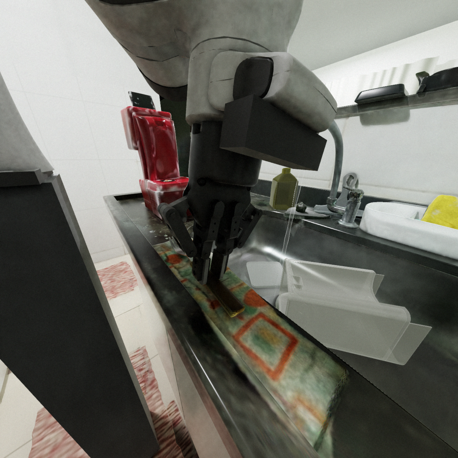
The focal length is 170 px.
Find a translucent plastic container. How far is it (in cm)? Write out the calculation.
Pixel: (321, 290)
Edge pixels: (344, 351), (364, 269)
Span in the image = √((364 − 344)² + (351 − 269)²) = 84 px
True span ≈ 14.9 cm
Depth = focal length × true span ÷ span in the image = 170 × 14.9 ÷ 84 = 30.2 cm
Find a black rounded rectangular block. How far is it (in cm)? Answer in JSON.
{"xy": [395, 92], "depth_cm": 37.6}
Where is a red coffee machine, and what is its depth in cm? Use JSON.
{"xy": [145, 120], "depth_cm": 41.1}
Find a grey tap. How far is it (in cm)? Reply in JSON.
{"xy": [335, 131], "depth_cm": 33.2}
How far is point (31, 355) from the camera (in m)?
0.29
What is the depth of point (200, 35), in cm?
12.2
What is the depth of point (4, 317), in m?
0.26
